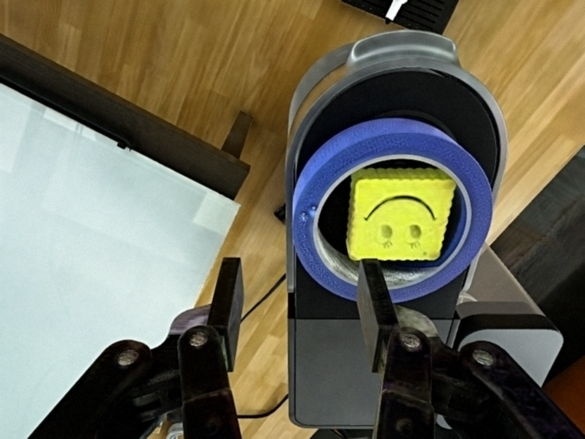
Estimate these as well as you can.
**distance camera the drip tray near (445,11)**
The drip tray near (445,11) sits about 40.9 centimetres away.

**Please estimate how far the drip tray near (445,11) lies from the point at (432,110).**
Roughly 29.8 centimetres in a straight line.

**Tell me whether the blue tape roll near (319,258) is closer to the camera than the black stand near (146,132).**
yes

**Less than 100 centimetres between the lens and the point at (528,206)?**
no

